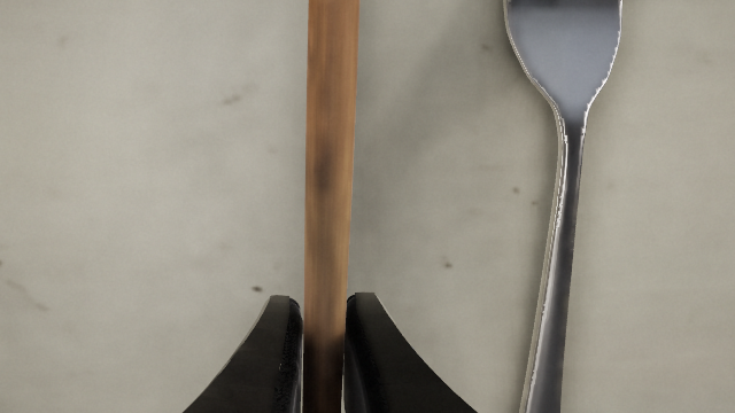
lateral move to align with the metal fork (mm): right: 50
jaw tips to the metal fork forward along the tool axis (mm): 29
